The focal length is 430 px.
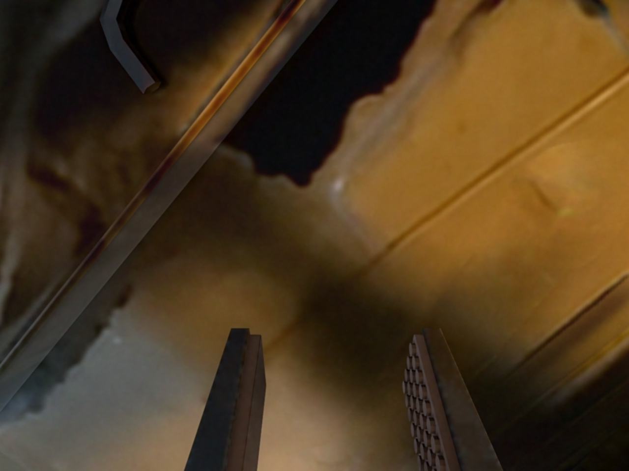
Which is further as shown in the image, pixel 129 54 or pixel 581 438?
pixel 581 438

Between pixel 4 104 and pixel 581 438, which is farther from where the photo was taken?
pixel 581 438

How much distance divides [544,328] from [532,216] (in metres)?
0.04

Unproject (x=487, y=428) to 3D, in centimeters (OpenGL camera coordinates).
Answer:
(6.2, -6.9, -15.5)

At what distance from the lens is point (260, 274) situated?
0.484 ft

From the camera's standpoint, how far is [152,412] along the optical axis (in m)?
0.16

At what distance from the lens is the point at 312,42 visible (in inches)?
5.28

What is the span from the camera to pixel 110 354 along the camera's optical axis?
6.07 inches

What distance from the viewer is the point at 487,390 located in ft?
0.50

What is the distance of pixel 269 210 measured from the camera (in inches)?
5.65

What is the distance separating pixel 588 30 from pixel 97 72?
14.8cm

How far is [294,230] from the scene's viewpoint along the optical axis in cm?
14.5

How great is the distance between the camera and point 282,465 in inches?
6.31

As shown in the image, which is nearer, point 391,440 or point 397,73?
point 397,73

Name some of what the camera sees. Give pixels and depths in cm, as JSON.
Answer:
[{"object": "hex key", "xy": [121, 42], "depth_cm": 12.0}]

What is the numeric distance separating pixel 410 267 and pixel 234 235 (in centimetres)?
6.0

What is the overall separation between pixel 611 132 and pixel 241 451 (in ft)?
0.46

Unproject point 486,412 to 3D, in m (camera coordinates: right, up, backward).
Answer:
(0.061, -0.063, -0.154)
